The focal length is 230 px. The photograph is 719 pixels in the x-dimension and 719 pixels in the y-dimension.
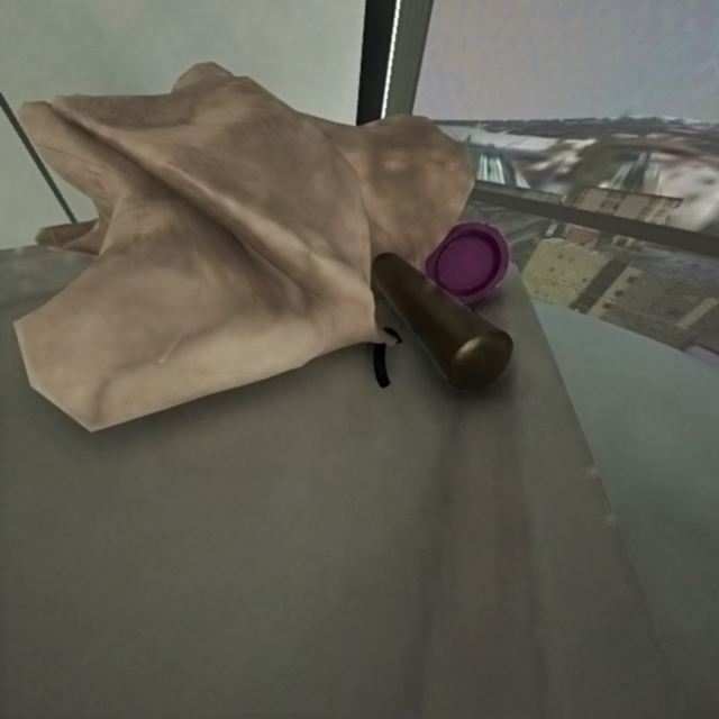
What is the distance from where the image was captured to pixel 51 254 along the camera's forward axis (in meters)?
0.11

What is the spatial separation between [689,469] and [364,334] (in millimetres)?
437

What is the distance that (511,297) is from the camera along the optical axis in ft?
0.47

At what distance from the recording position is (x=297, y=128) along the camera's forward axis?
5.3 centimetres

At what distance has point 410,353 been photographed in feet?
0.34

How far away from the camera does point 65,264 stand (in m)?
0.11

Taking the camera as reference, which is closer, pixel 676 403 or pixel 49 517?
pixel 49 517

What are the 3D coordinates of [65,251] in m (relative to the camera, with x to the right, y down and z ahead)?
(-0.151, -0.056, 0.118)

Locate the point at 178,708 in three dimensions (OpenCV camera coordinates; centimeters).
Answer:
(-2.6, 5.1, 3.3)

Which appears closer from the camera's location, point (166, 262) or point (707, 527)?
point (166, 262)

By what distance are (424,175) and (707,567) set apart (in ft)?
1.25

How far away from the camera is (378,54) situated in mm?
871

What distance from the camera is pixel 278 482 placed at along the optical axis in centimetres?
5.7

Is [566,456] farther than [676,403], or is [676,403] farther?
[676,403]

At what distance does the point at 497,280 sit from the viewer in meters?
0.13

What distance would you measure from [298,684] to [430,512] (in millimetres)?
37

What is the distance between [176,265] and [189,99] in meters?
0.06

